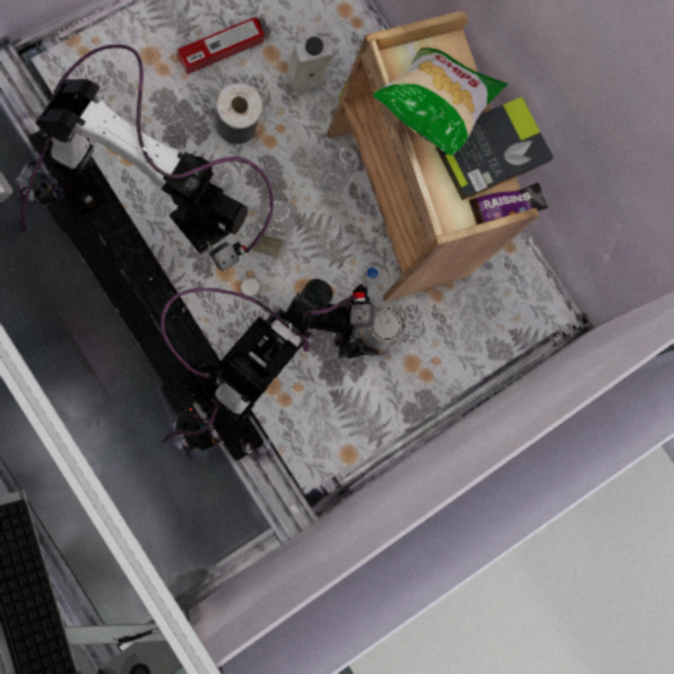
[request] how far away is the roll near [234, 109] from the camera in this shot
[m]
[reply] Approximately 2.31 m.
[request] What's the depth to the wooden shelf near [453, 252]? [m]
[reply] Approximately 1.97 m.
[request] From this vantage point, how far off is the white container near [302, 69]? [m]
[reply] Approximately 2.25 m.
[request] Using depth, how far is the wooden shelf near [453, 252] from the white container near [302, 69]? [m]
[reply] Approximately 0.57 m.
[request] Is the spot at pixel [57, 154] nearer the camera than the spot at pixel [40, 610], or is it the reverse?
[reply] The spot at pixel [40, 610].
[request] How far is the spot at pixel [40, 610] to the roll near [234, 109]? [m]
[reply] Approximately 1.13 m.
